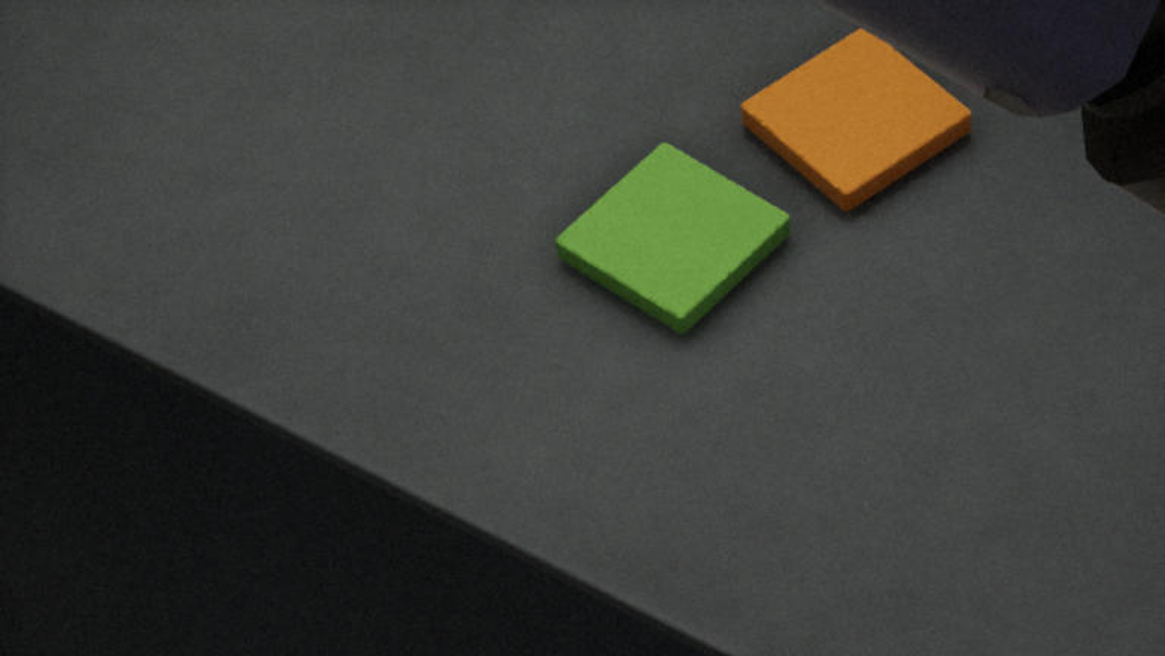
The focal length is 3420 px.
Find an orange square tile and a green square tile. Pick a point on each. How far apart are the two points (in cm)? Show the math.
Orange square tile: pixel (832, 108), depth ≈ 54.1 cm
Green square tile: pixel (643, 223), depth ≈ 52.9 cm
Offset across the image ≈ 3.5 cm
Depth offset = 54.1 - 52.9 = 1.2 cm
Straight-line distance = √(offset across the image² + depth offset²) = √(3.5² + 1.2²) = 3.7 cm
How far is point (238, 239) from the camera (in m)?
0.542
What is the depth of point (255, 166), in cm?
55.2
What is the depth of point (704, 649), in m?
0.485
